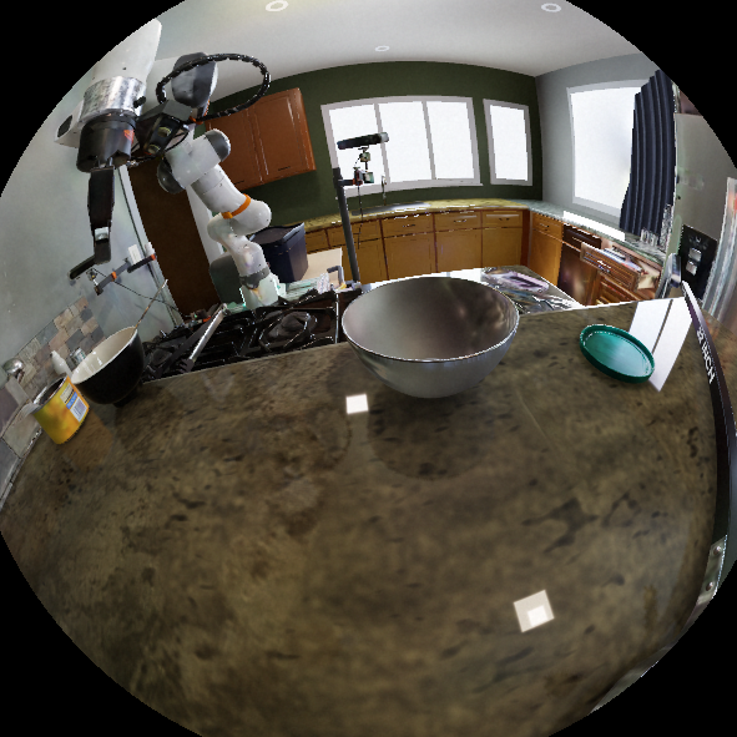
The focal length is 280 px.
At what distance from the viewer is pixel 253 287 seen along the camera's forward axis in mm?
941

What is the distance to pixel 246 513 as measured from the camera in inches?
5.91

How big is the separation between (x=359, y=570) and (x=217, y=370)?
25.0 centimetres

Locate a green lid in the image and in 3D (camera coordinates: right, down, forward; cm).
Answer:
(601,349), at (22.9, -1.8, 21.2)

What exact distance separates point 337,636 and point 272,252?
1.198 metres

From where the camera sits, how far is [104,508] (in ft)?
0.482

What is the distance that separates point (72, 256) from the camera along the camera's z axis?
2.030 feet

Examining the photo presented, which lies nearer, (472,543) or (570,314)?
(472,543)

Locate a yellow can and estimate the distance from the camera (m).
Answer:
(64, 424), 0.210 m

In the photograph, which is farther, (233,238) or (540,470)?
(233,238)

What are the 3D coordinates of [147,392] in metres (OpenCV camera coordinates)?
(-0.270, 0.030, 0.272)

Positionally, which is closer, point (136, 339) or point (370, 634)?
point (370, 634)

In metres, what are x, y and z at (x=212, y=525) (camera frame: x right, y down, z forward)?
(-0.100, 0.101, 0.143)

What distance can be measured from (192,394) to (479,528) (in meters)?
0.279

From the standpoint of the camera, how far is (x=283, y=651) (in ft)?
0.273

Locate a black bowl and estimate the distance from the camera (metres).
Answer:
(101,382), 0.210 metres

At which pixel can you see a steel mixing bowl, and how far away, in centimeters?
(420,344), 24.7 centimeters

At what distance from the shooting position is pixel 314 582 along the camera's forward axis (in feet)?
0.375

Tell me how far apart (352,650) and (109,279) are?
1286 millimetres

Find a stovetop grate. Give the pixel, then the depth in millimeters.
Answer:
[322, 339], 511 millimeters

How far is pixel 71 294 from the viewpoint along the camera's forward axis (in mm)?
637

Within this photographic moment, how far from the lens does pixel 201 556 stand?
0.410 ft
